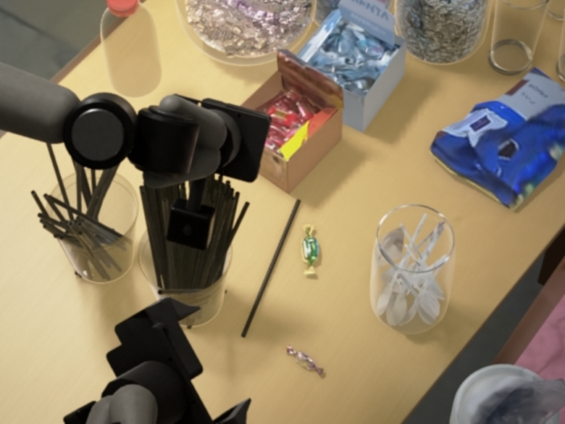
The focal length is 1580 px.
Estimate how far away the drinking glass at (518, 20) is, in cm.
196.7
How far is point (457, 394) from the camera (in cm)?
175.8
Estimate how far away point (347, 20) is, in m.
2.04
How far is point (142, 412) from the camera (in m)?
1.25
